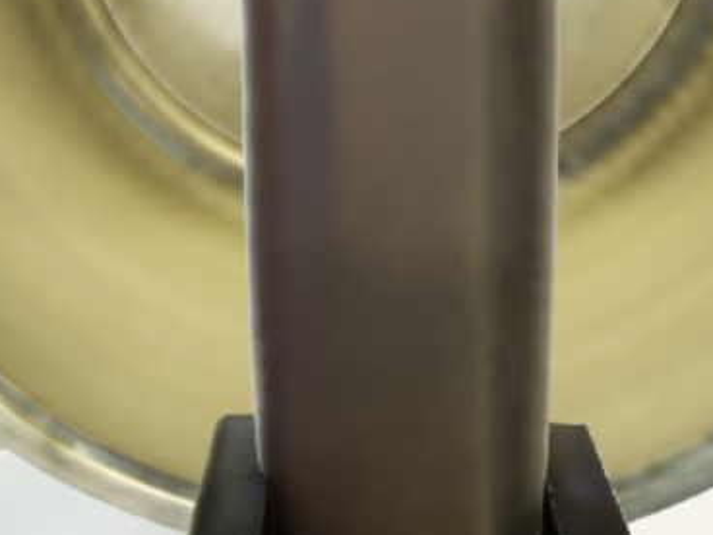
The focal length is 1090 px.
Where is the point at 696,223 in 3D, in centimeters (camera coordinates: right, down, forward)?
(6.9, -0.9, 22.0)

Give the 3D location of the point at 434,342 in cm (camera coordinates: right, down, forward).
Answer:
(0.7, 0.6, 9.4)

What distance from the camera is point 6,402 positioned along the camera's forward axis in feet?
0.591

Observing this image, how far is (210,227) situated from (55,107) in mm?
45

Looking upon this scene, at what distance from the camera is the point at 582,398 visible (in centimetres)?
21.1

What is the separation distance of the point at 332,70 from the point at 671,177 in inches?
6.20

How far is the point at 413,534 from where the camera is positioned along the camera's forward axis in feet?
0.318

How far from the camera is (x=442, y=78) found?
0.304ft

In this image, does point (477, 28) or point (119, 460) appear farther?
point (119, 460)

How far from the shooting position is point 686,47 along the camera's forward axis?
244 millimetres

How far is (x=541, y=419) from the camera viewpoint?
0.099m

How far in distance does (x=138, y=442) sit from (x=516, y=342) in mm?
116

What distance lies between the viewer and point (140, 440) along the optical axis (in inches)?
7.70

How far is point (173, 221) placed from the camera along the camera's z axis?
0.245 m

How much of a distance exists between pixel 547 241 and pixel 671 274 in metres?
0.129

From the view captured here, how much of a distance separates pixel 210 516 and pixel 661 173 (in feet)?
0.561

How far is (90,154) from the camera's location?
0.235m

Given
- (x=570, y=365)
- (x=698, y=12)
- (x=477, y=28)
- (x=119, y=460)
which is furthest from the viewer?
(x=698, y=12)

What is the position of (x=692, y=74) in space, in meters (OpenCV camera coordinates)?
(0.075, -0.043, 0.244)

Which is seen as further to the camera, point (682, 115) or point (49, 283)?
point (682, 115)

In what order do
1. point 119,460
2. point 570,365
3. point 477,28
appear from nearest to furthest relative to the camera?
point 477,28 → point 119,460 → point 570,365

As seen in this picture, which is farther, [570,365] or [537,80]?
[570,365]
